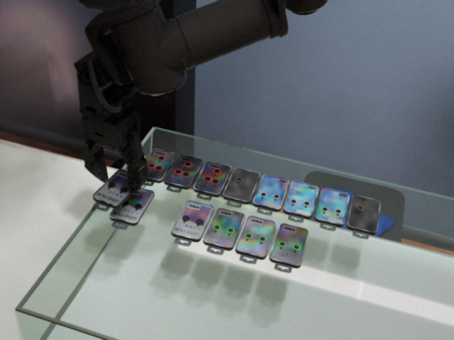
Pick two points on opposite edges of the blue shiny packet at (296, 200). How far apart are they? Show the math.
Actual size: about 5.6 cm
Opposite edges: (286, 198), (315, 205)
Apparent size = sqrt((315 - 286)^2 + (205 - 198)^2) = 30 px
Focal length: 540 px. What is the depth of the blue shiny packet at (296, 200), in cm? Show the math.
Distance = focal length * actual size / apparent size = 540 * 5.6 / 30 = 100.8 cm
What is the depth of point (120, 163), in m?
2.05
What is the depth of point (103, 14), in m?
0.75
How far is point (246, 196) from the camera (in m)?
1.03
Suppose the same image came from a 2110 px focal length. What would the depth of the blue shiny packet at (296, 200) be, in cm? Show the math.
Distance = focal length * actual size / apparent size = 2110 * 5.6 / 30 = 393.9 cm
